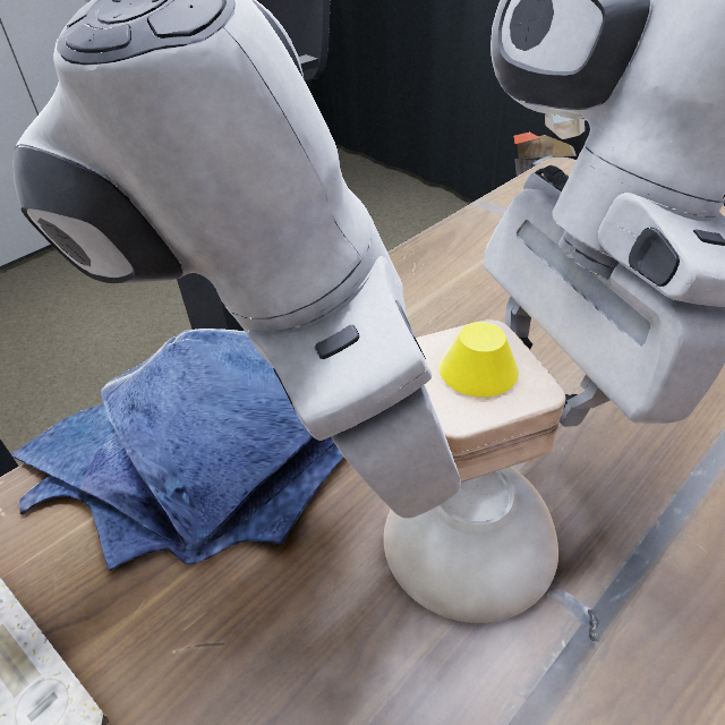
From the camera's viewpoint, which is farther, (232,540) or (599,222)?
(232,540)

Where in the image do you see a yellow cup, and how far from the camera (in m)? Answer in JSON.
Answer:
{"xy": [475, 366], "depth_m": 0.398}

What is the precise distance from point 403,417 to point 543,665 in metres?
0.255

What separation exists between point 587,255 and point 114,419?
42.6cm

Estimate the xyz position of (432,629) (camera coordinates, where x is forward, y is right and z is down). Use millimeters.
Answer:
(455, 51, 196)

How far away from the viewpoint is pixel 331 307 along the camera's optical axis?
0.966ft

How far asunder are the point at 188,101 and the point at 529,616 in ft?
1.350

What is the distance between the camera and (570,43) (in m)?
0.345

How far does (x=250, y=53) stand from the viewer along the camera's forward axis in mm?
228

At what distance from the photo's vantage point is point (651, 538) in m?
0.500

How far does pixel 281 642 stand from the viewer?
45.4cm

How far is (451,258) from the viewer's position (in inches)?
32.35

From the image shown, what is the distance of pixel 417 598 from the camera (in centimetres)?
46.7

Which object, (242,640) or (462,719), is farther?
(242,640)

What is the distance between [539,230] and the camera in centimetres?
44.2

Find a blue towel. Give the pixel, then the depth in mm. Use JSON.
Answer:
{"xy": [216, 483], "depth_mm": 528}

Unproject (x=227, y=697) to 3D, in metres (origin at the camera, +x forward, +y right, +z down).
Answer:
(0.428, -0.093, 0.231)

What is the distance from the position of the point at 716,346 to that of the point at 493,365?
0.409 feet

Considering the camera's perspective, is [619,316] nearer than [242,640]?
Yes
